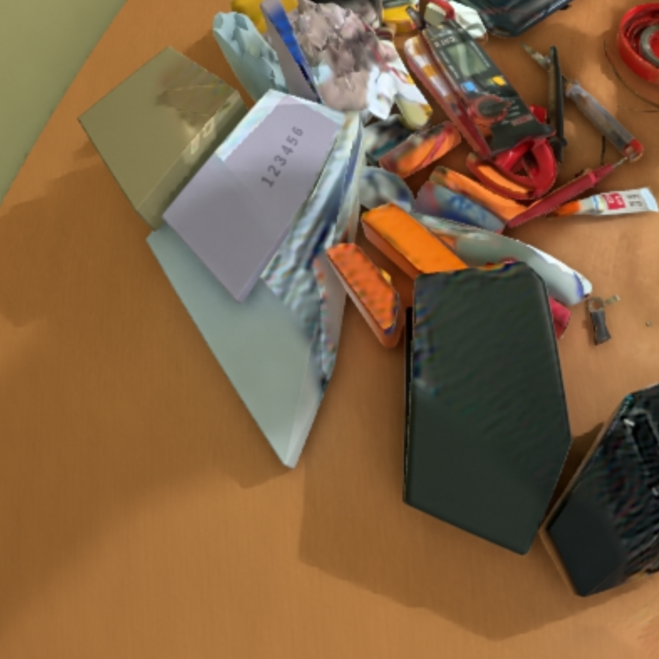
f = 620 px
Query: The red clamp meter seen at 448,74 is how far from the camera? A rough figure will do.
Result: Close to 43 cm.
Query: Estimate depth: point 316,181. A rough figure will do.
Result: I'd say 39 cm.
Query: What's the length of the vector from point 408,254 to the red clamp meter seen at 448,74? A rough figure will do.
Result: approx 15 cm
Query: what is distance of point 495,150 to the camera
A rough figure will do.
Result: I'd estimate 41 cm.
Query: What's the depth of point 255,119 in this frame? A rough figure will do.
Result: Somewhere near 38 cm.
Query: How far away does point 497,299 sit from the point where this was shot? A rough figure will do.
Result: About 35 cm.
